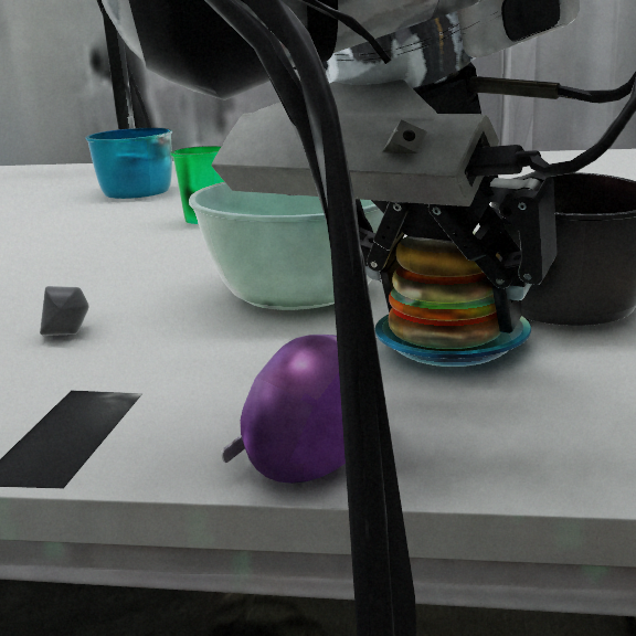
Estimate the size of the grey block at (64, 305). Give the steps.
Real size ≈ 3.3 cm
Endpoints: (63, 334), (66, 287)
Size in pixels = √((66 − 63)² + (334 − 287)²) = 47 px
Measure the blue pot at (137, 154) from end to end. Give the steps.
Real size ≈ 9.7 cm
Endpoints: (93, 163), (172, 163)
Size in pixels = 172 − 93 = 79 px
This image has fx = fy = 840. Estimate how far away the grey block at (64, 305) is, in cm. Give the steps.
Depth = focal length × real size ÷ size in pixels = 840 × 3.3 ÷ 47 = 59.0 cm
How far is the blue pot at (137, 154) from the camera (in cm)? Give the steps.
Depth = focal length × real size ÷ size in pixels = 840 × 9.7 ÷ 79 = 103.1 cm
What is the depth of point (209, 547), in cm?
39.1
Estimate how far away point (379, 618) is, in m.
0.130
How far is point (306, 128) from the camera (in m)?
0.171
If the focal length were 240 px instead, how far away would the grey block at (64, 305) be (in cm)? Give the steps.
Depth = focal length × real size ÷ size in pixels = 240 × 3.3 ÷ 47 = 16.9 cm
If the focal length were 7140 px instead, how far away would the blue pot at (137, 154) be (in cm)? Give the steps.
Depth = focal length × real size ÷ size in pixels = 7140 × 9.7 ÷ 79 = 876.7 cm
